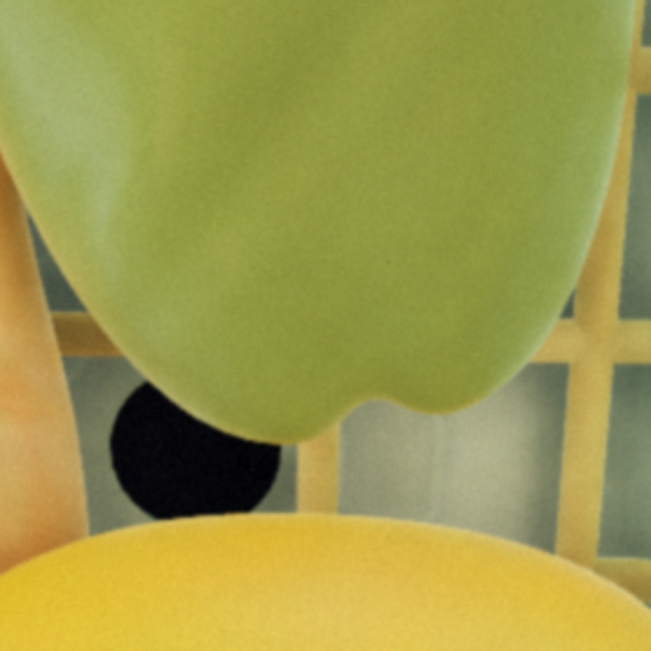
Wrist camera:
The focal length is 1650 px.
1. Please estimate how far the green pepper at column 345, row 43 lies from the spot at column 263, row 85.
0.006 m
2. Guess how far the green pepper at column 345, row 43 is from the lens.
0.102 m
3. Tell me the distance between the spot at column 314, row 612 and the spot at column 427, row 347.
0.023 m
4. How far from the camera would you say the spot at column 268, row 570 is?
0.125 m
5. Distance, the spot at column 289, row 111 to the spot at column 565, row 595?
0.051 m
